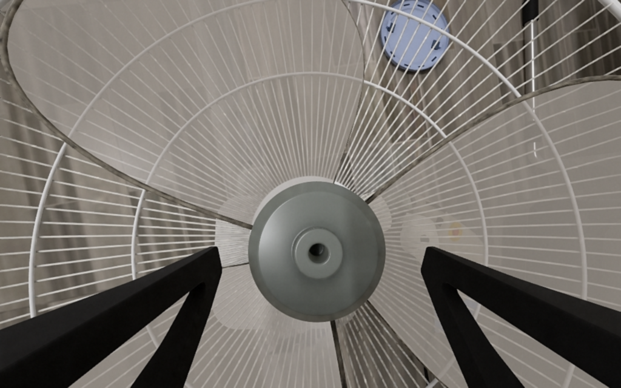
Depth-wise, along the approach, the point at (413, 89) lies in front of the fingers by 306 millimetres.
For a straight-on approach to the white wire fan guard at (612, 5), shift the end effector 167 millimetres to the right and 114 millimetres up.
From the lens, the point at (374, 63) is about 337 millimetres away.
The off-center distance of the point at (429, 97) from the gripper centerline is 187 millimetres to the right.
For alignment with the point at (413, 89), the direction of travel is right.
The lateral and vertical move bringing the gripper in line with the point at (374, 63) is 96 millimetres to the right and 118 millimetres up.
In the camera picture, the vertical way to aim at the point at (413, 89) is up.
